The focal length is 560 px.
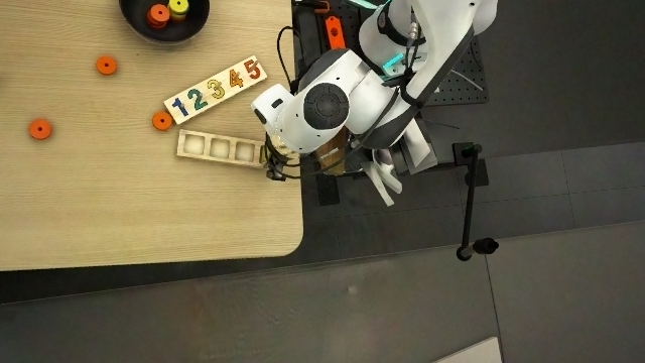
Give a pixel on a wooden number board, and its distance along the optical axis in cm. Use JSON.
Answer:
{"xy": [224, 90], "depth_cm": 113.9}

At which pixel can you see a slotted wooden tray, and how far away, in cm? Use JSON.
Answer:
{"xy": [204, 150], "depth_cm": 110.4}

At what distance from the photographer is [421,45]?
130.8cm

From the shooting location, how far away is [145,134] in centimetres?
108.6

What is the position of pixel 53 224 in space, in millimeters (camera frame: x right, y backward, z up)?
(-487, -1007, -78)

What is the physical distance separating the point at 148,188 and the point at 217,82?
0.26 metres

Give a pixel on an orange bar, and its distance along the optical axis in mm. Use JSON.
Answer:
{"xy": [332, 25], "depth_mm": 1369}

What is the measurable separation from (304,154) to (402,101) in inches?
7.57

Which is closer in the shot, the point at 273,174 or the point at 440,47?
the point at 440,47

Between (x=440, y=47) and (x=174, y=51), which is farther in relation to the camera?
(x=174, y=51)

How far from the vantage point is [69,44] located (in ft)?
3.50

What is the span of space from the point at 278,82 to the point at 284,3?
184 millimetres

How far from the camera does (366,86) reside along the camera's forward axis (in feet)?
2.87

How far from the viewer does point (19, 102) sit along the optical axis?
102.2 centimetres

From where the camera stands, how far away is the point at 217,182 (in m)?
1.12

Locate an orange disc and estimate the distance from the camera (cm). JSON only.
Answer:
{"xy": [44, 132], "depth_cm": 101.8}

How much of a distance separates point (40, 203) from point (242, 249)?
0.38m

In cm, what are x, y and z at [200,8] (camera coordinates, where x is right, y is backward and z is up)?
(-25.1, -113.9, 35.4)

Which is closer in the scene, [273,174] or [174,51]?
[273,174]

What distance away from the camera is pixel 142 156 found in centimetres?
107.7

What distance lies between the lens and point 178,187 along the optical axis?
42.92 inches
